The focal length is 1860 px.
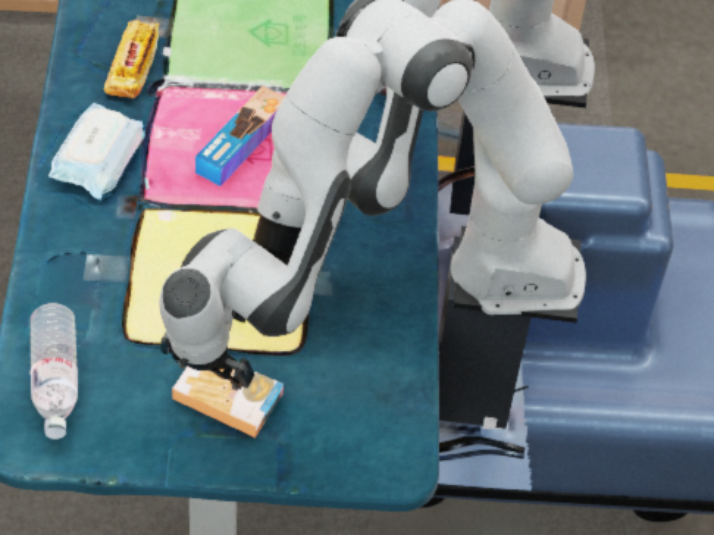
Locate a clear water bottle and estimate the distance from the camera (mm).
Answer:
(58, 363), 2852 mm

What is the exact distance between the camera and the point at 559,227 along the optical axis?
323.3cm

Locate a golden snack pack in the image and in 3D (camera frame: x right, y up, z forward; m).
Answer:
[122, 84], at (-0.416, 0.325, 3.294)

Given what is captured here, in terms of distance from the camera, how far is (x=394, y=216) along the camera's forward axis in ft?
10.44

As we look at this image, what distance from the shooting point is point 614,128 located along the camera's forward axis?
10.863 ft

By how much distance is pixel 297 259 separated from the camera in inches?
101.56

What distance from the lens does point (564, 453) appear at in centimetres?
340.8

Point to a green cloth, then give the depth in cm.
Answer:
[244, 30], 345.0 cm

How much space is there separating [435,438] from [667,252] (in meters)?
0.63

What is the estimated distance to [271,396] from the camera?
2.89 meters

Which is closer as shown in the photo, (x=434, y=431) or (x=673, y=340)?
(x=434, y=431)

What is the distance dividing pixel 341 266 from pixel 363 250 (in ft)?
0.17

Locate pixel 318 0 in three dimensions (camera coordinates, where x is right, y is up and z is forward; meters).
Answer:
(-0.074, 0.503, 3.514)

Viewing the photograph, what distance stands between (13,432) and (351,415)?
0.53 metres

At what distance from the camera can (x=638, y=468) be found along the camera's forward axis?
3439 millimetres

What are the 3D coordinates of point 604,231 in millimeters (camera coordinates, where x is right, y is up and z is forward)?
(429, 62, 3239)

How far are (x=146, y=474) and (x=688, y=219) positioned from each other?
137.7 cm

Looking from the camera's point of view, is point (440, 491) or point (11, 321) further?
point (440, 491)

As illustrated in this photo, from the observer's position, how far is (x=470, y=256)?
3034 mm

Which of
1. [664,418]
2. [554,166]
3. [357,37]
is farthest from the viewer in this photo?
[664,418]
